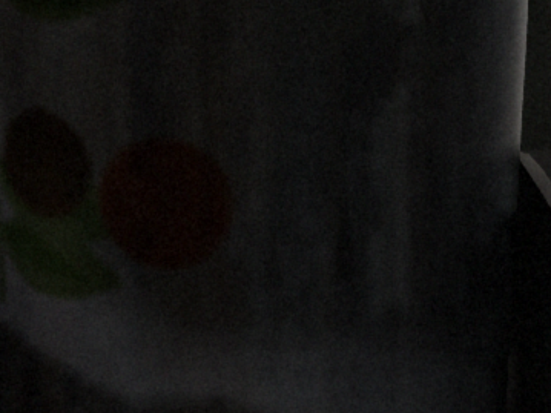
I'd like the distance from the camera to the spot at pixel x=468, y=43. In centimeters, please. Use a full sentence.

The estimated depth of the spot at pixel x=468, y=43 from the camera is 9.4 cm.

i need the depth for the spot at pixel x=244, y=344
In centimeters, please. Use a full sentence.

From the lens, the spot at pixel x=244, y=344 is about 9.3 cm away.

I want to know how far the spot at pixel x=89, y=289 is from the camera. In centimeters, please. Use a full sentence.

As far as I can tell, the spot at pixel x=89, y=289 is 9.4 cm from the camera.

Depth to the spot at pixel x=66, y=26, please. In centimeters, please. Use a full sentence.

The camera sees the spot at pixel x=66, y=26 at a depth of 8.9 cm.

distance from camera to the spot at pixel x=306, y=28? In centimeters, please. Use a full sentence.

The spot at pixel x=306, y=28 appears at a camera distance of 8.7 cm.

